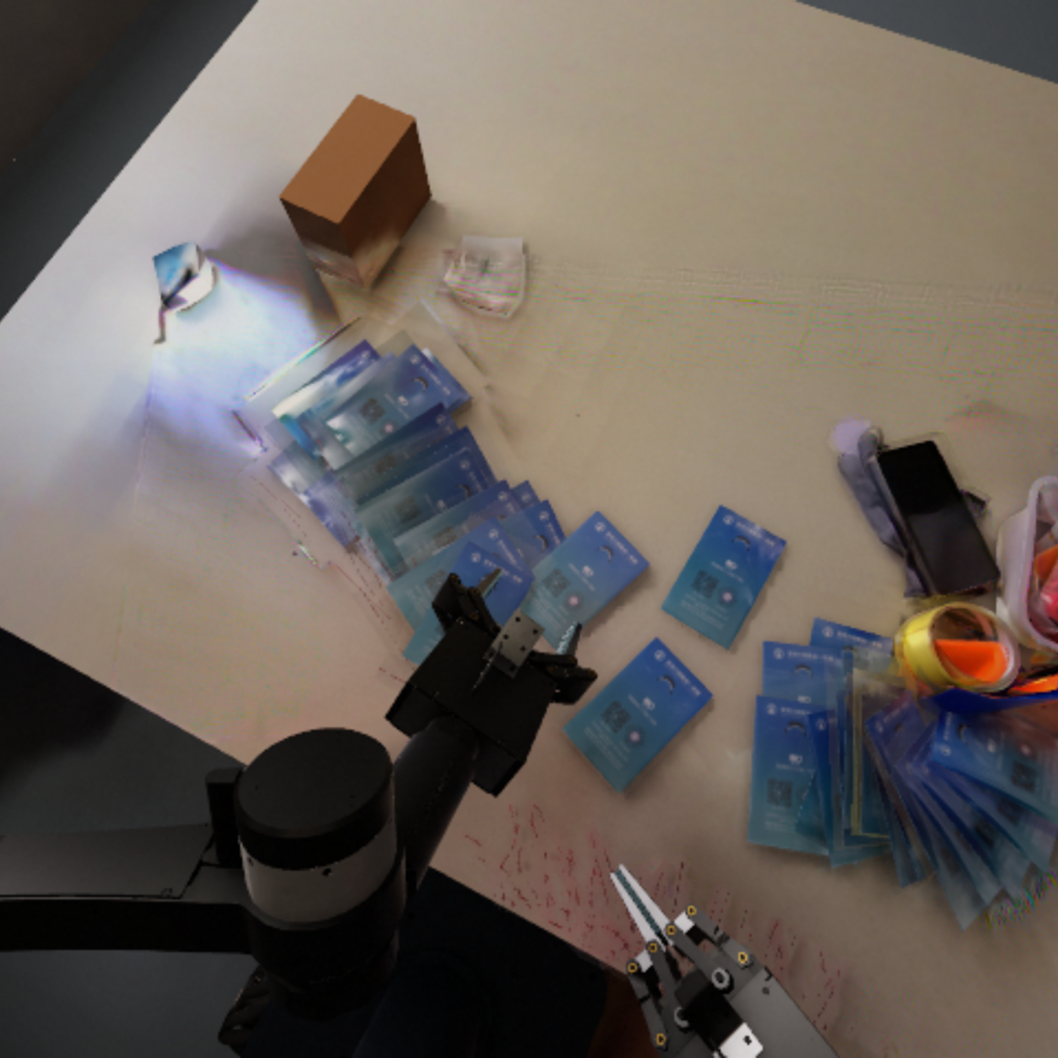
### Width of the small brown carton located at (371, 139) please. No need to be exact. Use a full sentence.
The true width of the small brown carton located at (371, 139) is 13 cm.

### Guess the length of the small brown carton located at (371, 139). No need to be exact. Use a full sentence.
The estimate for the length of the small brown carton located at (371, 139) is 20 cm.

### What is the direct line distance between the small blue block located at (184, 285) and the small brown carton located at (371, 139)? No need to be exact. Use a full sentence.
The direct distance between the small blue block located at (184, 285) and the small brown carton located at (371, 139) works out to 28 cm.

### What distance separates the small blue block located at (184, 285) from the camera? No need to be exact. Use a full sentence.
From the viewpoint of this photo, the small blue block located at (184, 285) is 74 cm away.

